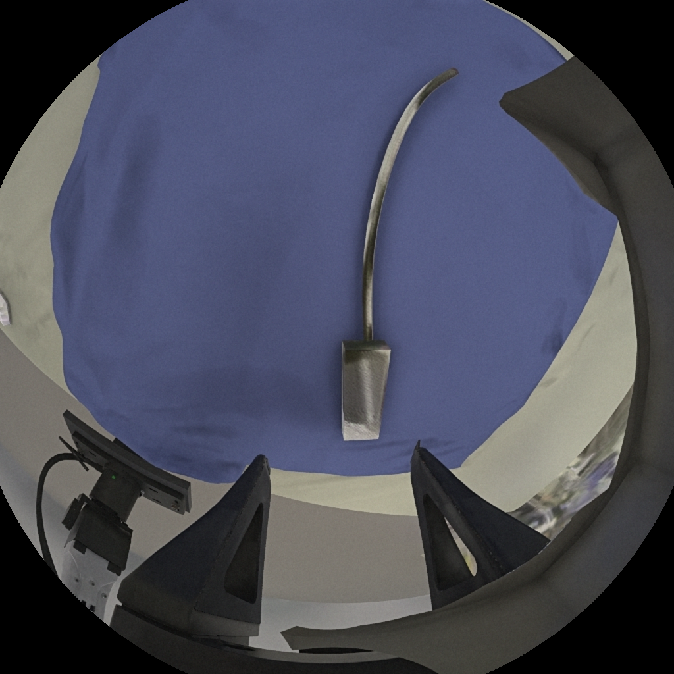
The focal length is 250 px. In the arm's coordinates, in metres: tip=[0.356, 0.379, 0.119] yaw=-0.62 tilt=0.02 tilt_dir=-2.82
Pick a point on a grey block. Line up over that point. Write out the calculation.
Grey block: pixel (364, 394)
Going straight down, the gripper lands at: (338, 373)
Offset right in the picture: about 0.015 m
Offset up in the picture: about -0.007 m
Picture right, in the arm's axes = (cos(yaw), sin(yaw)) = (cos(-0.62), sin(-0.62)) = (0.814, -0.581)
Picture up, in the arm's axes = (-sin(yaw), cos(yaw)) = (0.581, 0.814)
Move = offset right * picture right + offset up * picture up = 0.015 * (0.814, -0.581) + (-0.007) * (0.581, 0.814) = (0.008, -0.014) m
Target = tip + move = (0.356, 0.379) + (0.008, -0.014) = (0.364, 0.365) m
Distance to move = sqrt(0.008^2 + (-0.014)^2) = 0.016 m
Lined up to begin with (within 0.02 m)? 0.016 < 0.02, so yes
